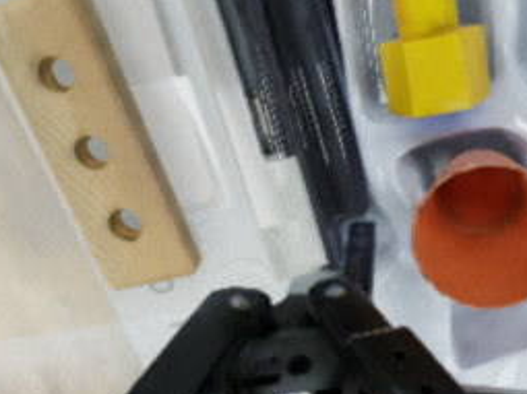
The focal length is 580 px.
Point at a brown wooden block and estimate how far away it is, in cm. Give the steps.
Position in the image: (60, 133)
Opposite edges: (45, 160), (142, 118)
Size in pixels = sqrt((142 - 45)**2 + (160 - 118)**2) = 106 px
True size ~ 4.0 cm
Distance = focal length * true size / size in pixels = 580 * 4.0 / 106 = 21.9 cm
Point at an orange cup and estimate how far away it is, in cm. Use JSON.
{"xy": [490, 203], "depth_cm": 20.1}
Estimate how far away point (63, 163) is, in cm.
21.7
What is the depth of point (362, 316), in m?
0.113
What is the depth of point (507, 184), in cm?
19.8
